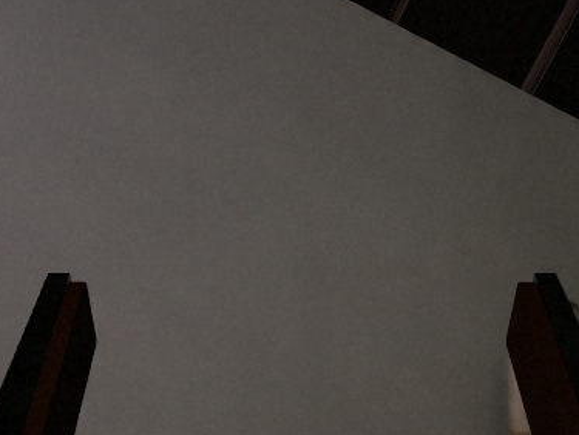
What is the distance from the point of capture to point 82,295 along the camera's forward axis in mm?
148

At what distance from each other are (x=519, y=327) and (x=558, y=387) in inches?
0.78

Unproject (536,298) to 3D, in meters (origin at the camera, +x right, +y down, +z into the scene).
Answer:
(0.041, 0.014, 0.147)

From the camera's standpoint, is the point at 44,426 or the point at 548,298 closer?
the point at 44,426

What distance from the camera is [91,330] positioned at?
155 mm

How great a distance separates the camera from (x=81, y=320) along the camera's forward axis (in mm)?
147

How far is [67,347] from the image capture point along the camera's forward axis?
5.43 inches

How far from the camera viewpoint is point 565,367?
0.442 ft

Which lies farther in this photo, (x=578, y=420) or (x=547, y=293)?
(x=547, y=293)

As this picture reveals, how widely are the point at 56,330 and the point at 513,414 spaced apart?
216 mm

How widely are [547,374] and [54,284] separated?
82 mm

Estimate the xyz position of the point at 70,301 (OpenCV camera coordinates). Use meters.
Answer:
(-0.037, 0.014, 0.146)

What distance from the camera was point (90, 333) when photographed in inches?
6.06

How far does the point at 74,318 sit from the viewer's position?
14.3 centimetres

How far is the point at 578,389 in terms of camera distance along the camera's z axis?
0.428 feet

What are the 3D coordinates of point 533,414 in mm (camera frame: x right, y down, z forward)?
(39, 32, 142)

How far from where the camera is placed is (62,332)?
0.461 ft

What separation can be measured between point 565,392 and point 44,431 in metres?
0.08
